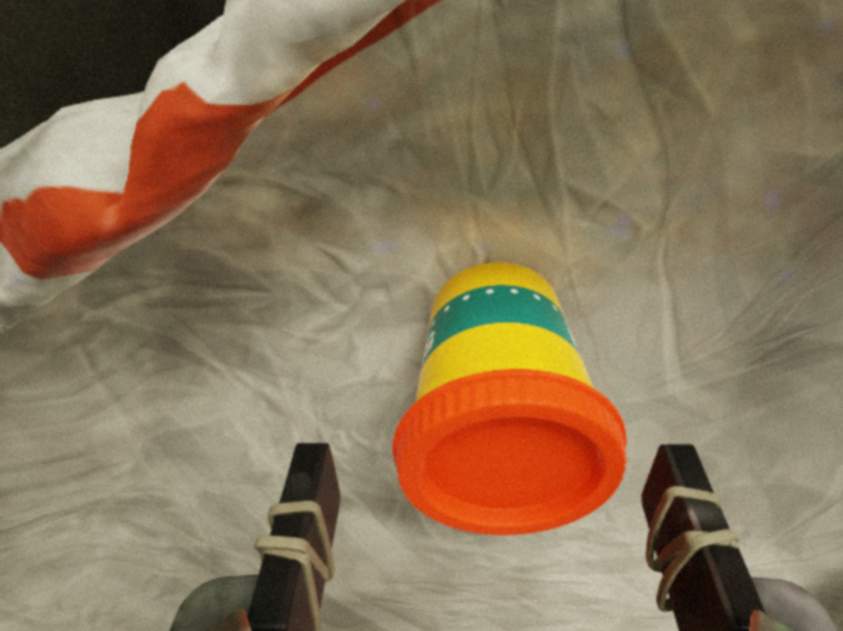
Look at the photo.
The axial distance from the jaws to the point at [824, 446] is 4.3 cm.
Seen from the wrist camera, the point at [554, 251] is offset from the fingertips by 1.9 cm to the right.
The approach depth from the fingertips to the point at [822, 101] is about 4.2 cm.
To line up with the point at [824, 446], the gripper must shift right.
